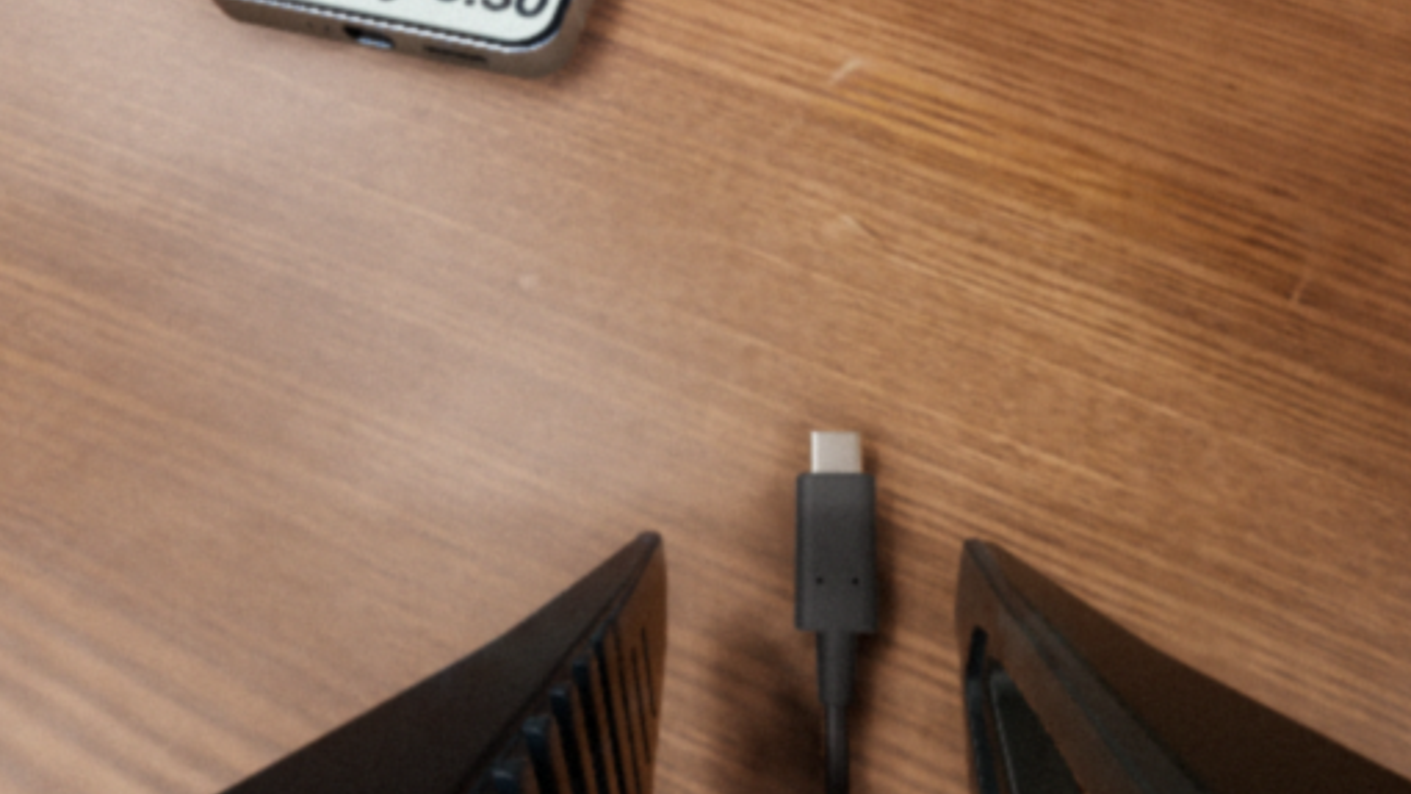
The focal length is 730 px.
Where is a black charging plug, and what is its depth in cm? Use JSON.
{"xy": [825, 554], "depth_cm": 10.4}
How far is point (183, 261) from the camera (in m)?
0.124
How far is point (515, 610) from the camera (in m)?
0.108
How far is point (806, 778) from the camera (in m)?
0.102
